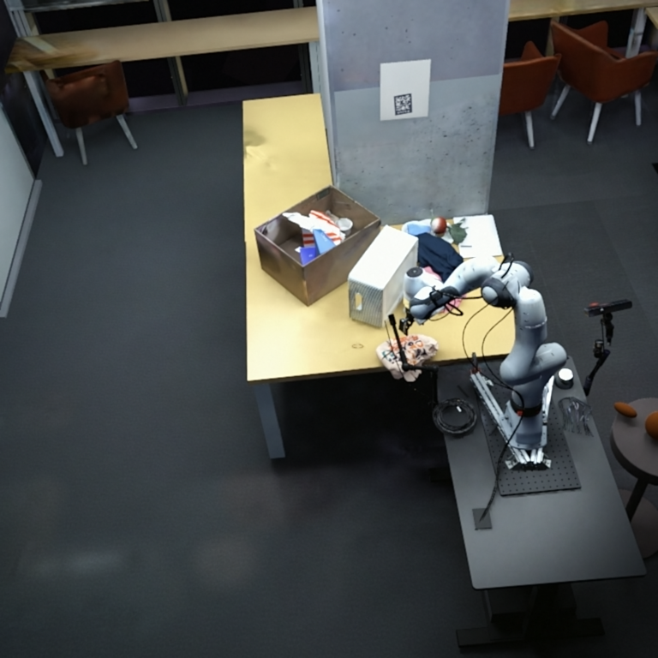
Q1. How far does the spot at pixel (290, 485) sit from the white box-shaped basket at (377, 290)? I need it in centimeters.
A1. About 115cm.

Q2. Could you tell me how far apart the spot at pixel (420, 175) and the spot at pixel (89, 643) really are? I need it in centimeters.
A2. Roughly 262cm.

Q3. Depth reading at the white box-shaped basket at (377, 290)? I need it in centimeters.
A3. 338cm.

